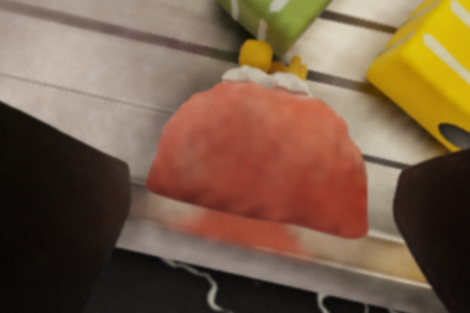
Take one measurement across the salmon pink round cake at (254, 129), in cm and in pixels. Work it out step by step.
Actual size ~ 4.5 cm
Endpoints: (178, 110), (361, 156)
Size in the image = sqrt((361 - 178)**2 + (156 - 110)**2) = 189 px
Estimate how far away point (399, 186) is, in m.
0.091
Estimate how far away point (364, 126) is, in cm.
11.8
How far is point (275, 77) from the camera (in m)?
0.091
